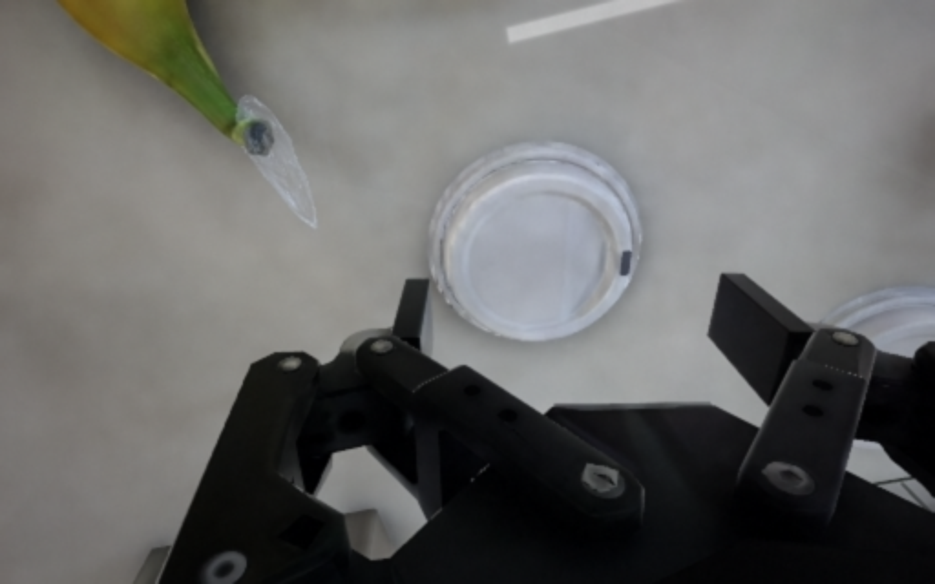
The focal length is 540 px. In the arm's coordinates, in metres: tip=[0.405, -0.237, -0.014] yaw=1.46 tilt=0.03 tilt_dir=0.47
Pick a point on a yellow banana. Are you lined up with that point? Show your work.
Yellow banana: pixel (134, 26)
Going straight down, the gripper lands at: (543, 235)
Gap right in the picture ~ -0.130 m
Gap up in the picture ~ 0.077 m
Picture right, in the arm's axes = (cos(yaw), sin(yaw)) = (cos(1.46), sin(1.46)) = (0.111, 0.994)
Picture up, in the arm's axes = (-sin(yaw), cos(yaw)) = (-0.994, 0.111)
Move = gap right * picture right + gap up * picture up = -0.130 * (0.111, 0.994) + 0.077 * (-0.994, 0.111) = (-0.091, -0.121) m
Target = tip + move = (0.405, -0.237) + (-0.091, -0.121) = (0.314, -0.358) m
Length of the move = sqrt((-0.091)**2 + (-0.121)**2) = 0.151 m
Lined up (within 0.02 m)? 0.151 >= 0.02, so no
